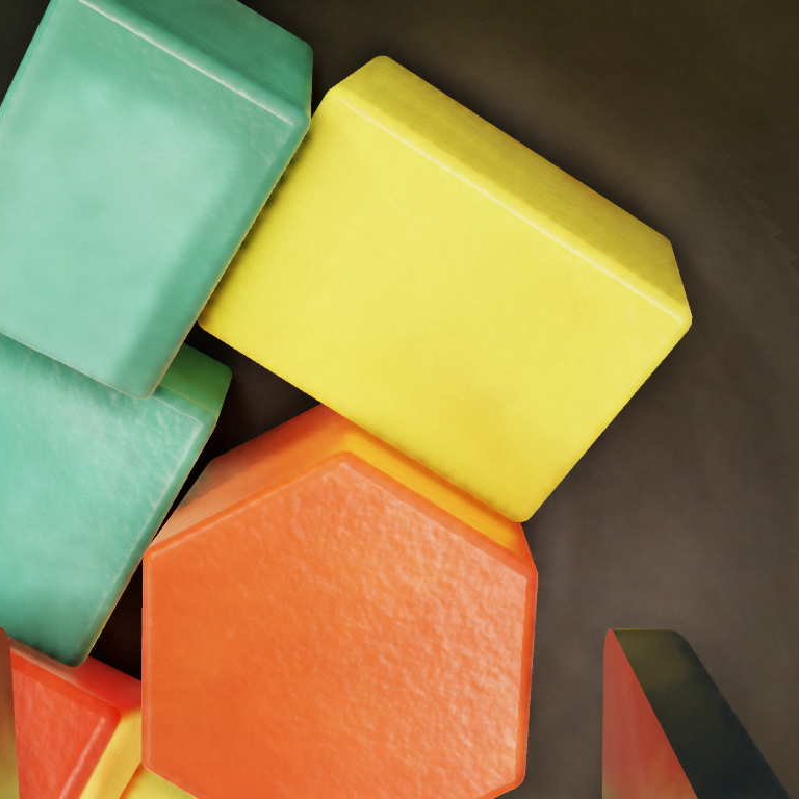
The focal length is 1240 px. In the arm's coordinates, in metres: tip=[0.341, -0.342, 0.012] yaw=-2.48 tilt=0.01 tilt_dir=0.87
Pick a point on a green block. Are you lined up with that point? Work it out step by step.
Green block: pixel (184, 120)
Going straight down, the gripper lands at: (311, 693)
Error right in the picture: about -0.009 m
Error up in the picture: about 0.053 m
Picture right, in the arm's axes = (cos(yaw), sin(yaw)) = (cos(-2.48), sin(-2.48)) = (-0.789, -0.614)
Picture up, in the arm's axes = (-sin(yaw), cos(yaw)) = (0.614, -0.789)
Move = error right * picture right + error up * picture up = -0.009 * (-0.789, -0.614) + 0.053 * (0.614, -0.789) = (0.040, -0.036) m
Target = tip + move = (0.341, -0.342) + (0.040, -0.036) = (0.381, -0.378) m
Distance to move = sqrt(0.040^2 + (-0.036)^2) = 0.054 m
Lined up (within 0.02 m)? 0.054 >= 0.02, so no
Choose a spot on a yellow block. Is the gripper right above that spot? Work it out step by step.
Yellow block: pixel (496, 286)
Going straight down, the gripper lands at: (311, 693)
Error right in the picture: about 0.018 m
Error up in the picture: about 0.038 m
Picture right, in the arm's axes = (cos(yaw), sin(yaw)) = (cos(-2.48), sin(-2.48)) = (-0.789, -0.614)
Picture up, in the arm's axes = (-sin(yaw), cos(yaw)) = (0.614, -0.789)
Move = error right * picture right + error up * picture up = 0.018 * (-0.789, -0.614) + 0.038 * (0.614, -0.789) = (0.009, -0.041) m
Target = tip + move = (0.341, -0.342) + (0.009, -0.041) = (0.350, -0.383) m
Distance to move = sqrt(0.009^2 + (-0.041)^2) = 0.042 m
Lined up (within 0.02 m)? 0.042 >= 0.02, so no
